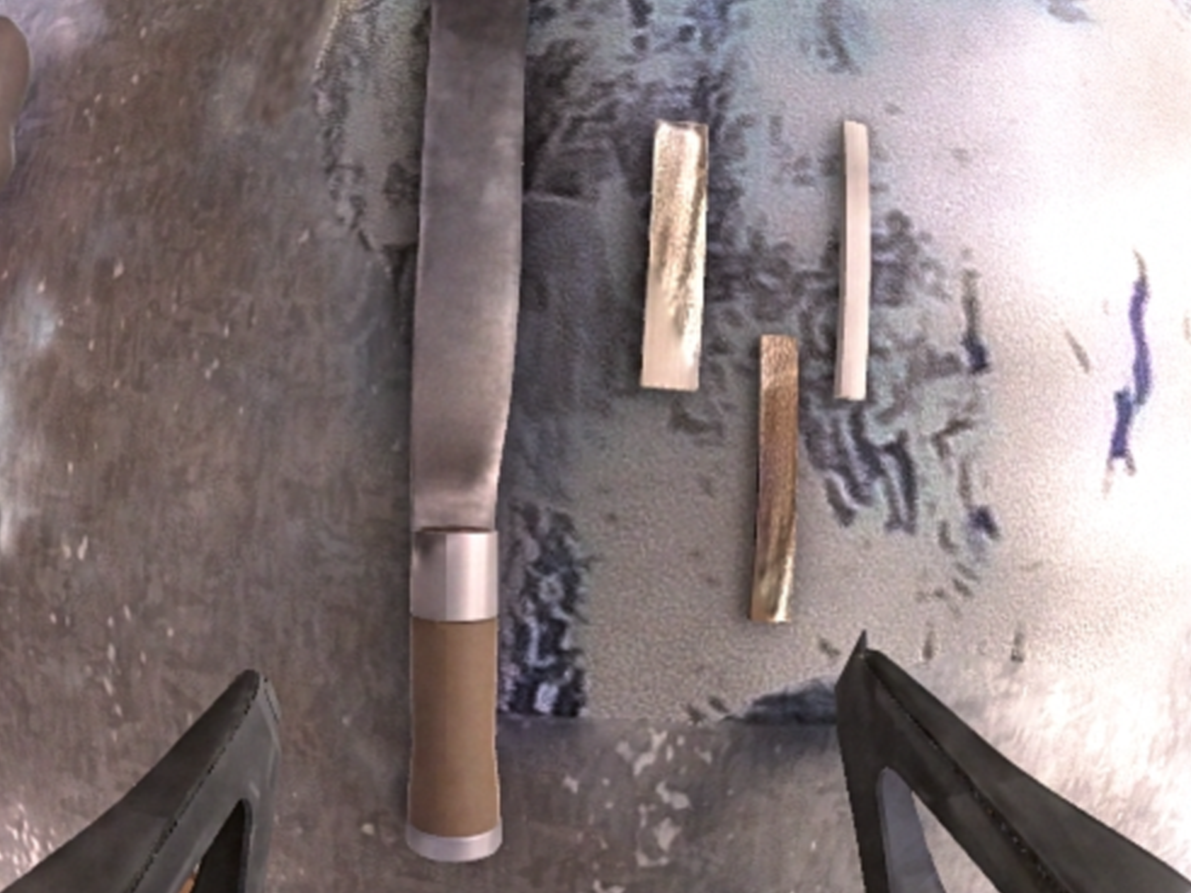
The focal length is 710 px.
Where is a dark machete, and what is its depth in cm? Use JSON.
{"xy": [445, 646], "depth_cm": 23.7}
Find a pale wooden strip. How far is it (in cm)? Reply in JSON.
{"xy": [855, 217], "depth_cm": 26.7}
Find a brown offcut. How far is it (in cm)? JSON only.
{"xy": [782, 459], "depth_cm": 26.4}
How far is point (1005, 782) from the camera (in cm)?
6.4
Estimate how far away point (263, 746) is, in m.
0.09
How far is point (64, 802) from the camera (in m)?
0.27
